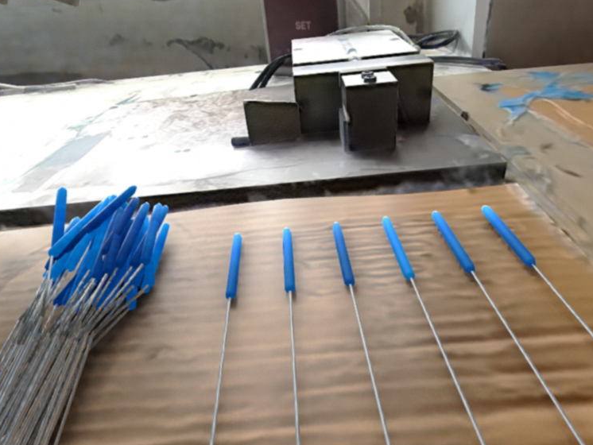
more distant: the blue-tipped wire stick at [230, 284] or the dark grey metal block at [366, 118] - the dark grey metal block
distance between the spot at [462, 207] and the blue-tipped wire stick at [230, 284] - 0.12 metres
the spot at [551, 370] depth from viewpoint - 0.13 metres
